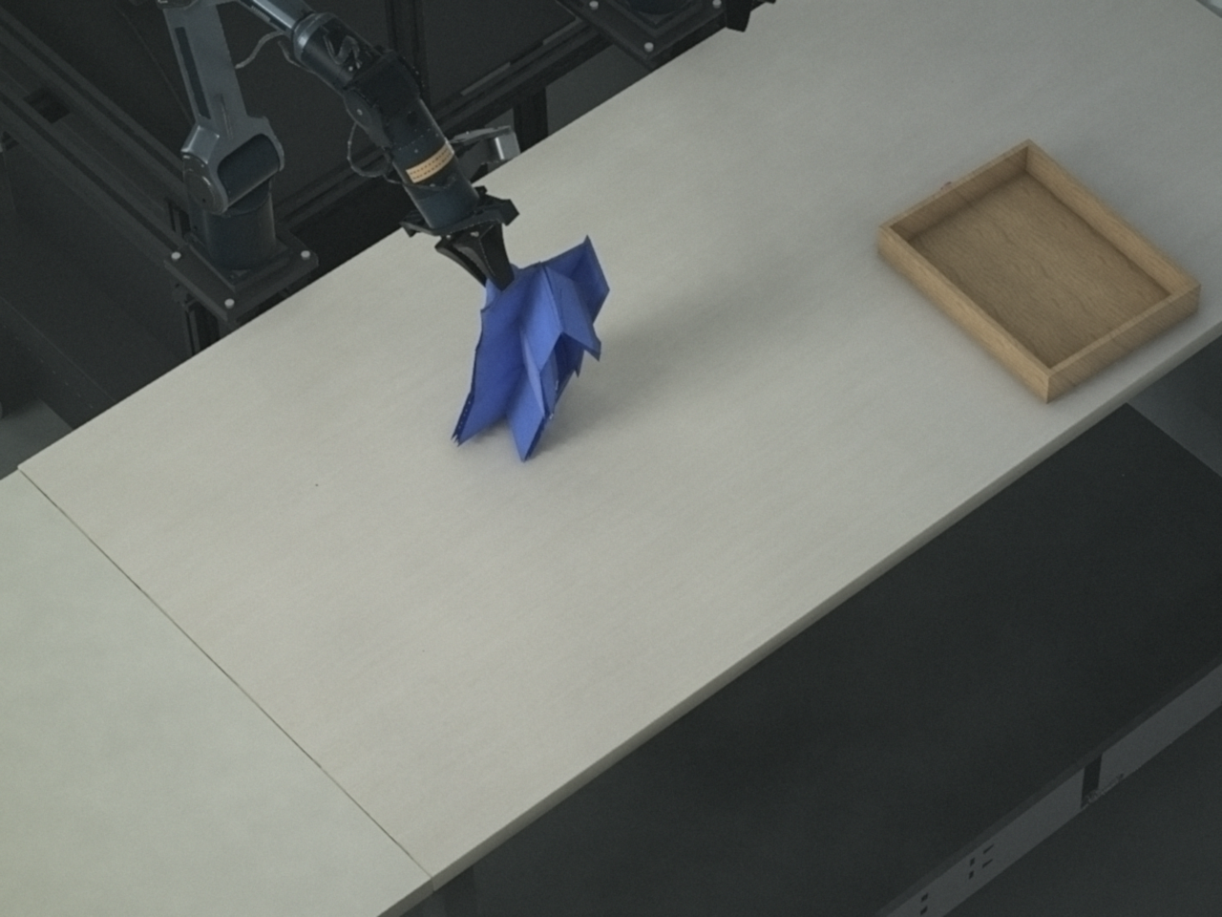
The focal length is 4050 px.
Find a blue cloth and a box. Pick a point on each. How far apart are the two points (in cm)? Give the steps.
Blue cloth: pixel (558, 328), depth ≈ 402.9 cm
Box: pixel (989, 276), depth ≈ 434.6 cm
Difference across the image ≈ 46.3 cm
Depth difference = 434.6 - 402.9 = 31.7 cm
Total distance = √(difference across the image² + depth difference²) = √(46.3² + 31.7²) = 56.1 cm
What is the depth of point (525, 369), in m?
4.184
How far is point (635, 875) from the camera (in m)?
4.766
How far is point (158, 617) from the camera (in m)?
4.081
